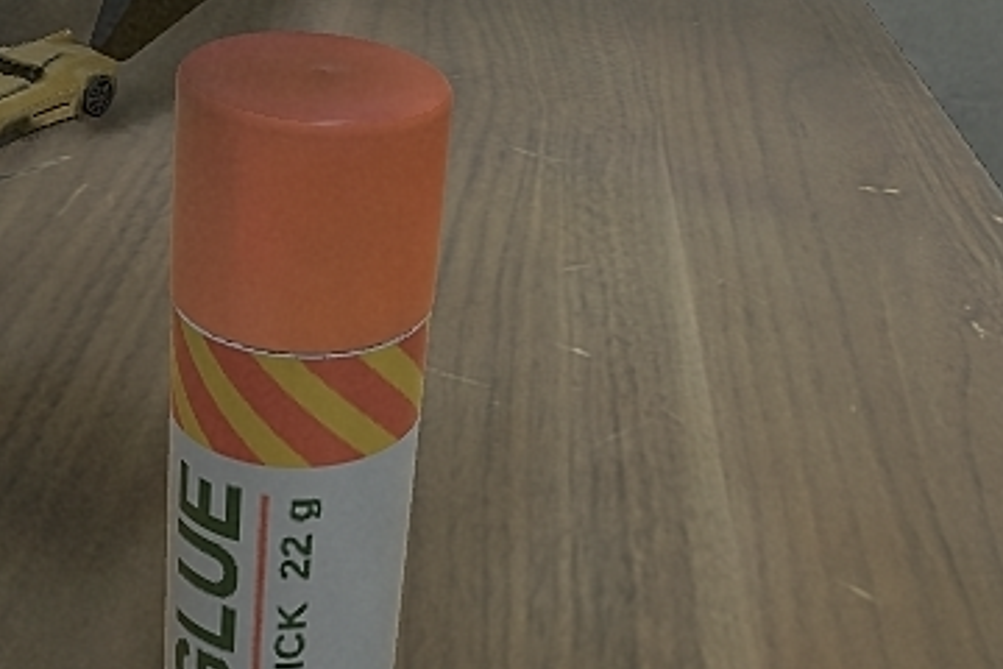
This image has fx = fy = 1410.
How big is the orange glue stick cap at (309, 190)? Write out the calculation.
Real size ≈ 3.4 cm
Edge pixels: (302, 353), (317, 33)
Apparent size = sqrt((317 - 302)^2 + (353 - 33)^2) = 320 px
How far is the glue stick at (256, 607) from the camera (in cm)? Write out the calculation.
Real size ≈ 2.5 cm
Edge pixels: (167, 605), (397, 612)
Apparent size = sqrt((397 - 167)^2 + (612 - 605)^2) = 230 px
Distance = focal length * real size / apparent size = 1410 * 2.5 / 230 = 15.3 cm
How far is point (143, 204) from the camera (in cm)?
33.6
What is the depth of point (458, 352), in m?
0.299
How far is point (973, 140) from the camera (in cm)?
101.9
